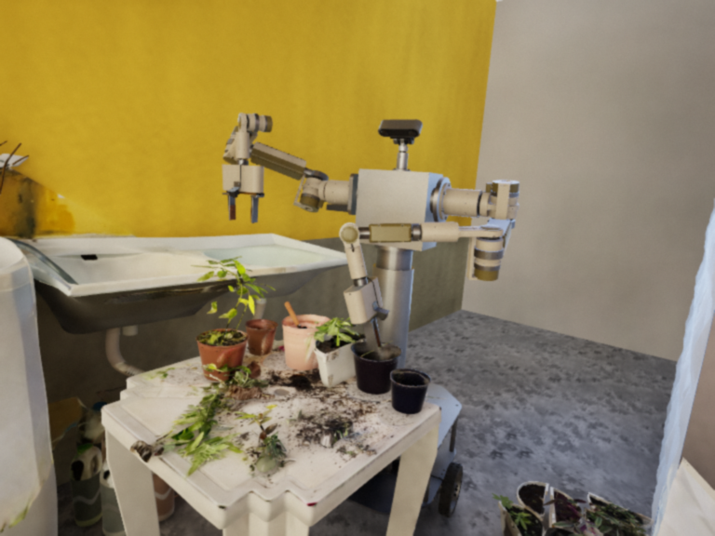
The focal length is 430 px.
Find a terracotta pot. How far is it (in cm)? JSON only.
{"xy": [228, 355], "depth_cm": 116.1}
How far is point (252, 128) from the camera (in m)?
1.360
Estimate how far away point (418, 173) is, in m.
1.480
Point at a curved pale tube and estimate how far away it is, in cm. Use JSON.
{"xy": [110, 351], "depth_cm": 160.2}
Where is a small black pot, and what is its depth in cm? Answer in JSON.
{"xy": [408, 388], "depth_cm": 105.3}
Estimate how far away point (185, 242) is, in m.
1.931
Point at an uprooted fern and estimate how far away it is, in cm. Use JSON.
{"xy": [202, 419], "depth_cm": 94.7}
